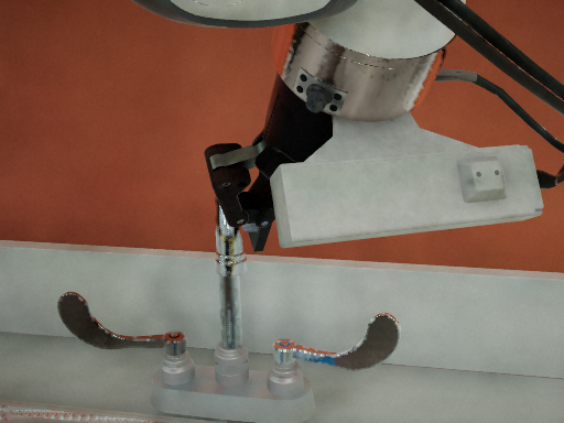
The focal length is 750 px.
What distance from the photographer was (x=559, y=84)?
23.3 cm

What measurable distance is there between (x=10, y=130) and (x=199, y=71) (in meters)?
0.215

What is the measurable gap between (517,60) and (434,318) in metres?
0.527

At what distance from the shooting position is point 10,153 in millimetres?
778

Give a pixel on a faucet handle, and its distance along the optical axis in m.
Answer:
(377, 346), 0.623 m

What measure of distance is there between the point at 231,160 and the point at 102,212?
367 mm

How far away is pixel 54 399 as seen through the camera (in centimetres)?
70.6

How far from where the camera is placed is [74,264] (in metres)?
0.787

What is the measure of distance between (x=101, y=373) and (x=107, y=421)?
0.089 m

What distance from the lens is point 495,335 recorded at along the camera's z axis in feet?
2.360

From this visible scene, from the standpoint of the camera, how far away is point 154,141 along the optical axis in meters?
0.741

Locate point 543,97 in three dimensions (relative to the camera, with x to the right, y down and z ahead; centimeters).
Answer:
(8.3, -3.6, 23.7)

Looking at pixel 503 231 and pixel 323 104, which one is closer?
pixel 323 104

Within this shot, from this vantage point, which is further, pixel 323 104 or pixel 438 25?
pixel 323 104

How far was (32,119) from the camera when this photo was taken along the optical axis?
76.0cm

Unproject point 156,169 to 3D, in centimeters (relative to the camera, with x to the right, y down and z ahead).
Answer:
(-12.5, -4.2, 75.1)

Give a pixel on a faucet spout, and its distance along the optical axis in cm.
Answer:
[229, 296], 65.3 cm

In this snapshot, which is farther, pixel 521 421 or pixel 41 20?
pixel 41 20

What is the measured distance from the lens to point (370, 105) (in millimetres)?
365
